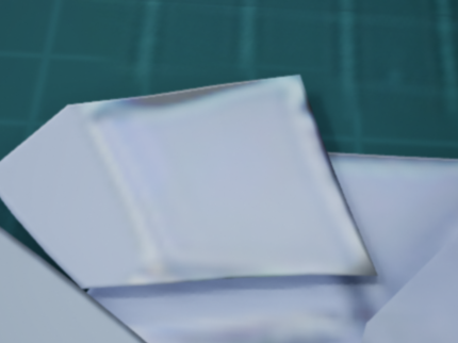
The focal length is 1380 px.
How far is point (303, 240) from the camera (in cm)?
29.3
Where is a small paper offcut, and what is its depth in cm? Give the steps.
Location: (209, 199)
Endpoints: (12, 214), (336, 175)
Apparent size = √((336 - 12)² + (214 - 175)²) = 326 px
True size ≈ 7.2 cm
Distance = focal length × true size / apparent size = 1380 × 7.2 / 326 = 30.5 cm
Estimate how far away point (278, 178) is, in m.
0.307
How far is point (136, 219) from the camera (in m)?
0.297
